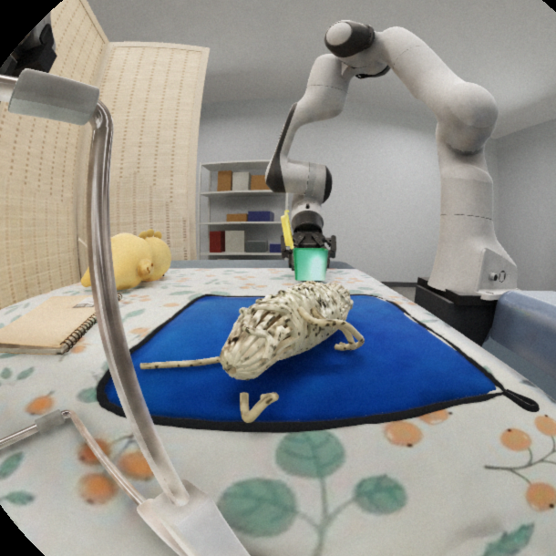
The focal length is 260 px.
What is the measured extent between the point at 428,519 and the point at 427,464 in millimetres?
31

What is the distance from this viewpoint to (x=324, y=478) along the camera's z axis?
0.280ft

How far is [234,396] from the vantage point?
0.146 meters

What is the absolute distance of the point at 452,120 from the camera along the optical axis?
0.990 ft

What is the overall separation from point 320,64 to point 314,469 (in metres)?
0.744

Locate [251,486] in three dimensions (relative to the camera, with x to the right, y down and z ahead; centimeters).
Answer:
(-1.4, 8.6, 8.2)

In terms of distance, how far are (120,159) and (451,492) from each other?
1.121 metres

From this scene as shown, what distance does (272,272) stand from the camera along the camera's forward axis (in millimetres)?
621

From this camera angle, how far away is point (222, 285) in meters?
0.476

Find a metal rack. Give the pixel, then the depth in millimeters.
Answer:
[199,527], 36 millimeters

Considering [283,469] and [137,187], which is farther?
[137,187]

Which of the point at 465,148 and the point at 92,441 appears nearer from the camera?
the point at 92,441

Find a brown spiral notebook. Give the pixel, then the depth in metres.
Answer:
[51,318], 0.242 metres

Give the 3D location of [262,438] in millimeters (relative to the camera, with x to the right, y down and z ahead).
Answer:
(-10, 81, 113)

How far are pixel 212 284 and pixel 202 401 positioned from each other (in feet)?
1.177

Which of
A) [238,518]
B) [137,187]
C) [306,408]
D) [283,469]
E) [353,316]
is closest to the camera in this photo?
[238,518]

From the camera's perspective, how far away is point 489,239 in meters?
0.342

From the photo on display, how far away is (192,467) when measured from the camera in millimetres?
91

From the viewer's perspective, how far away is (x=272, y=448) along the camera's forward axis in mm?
106
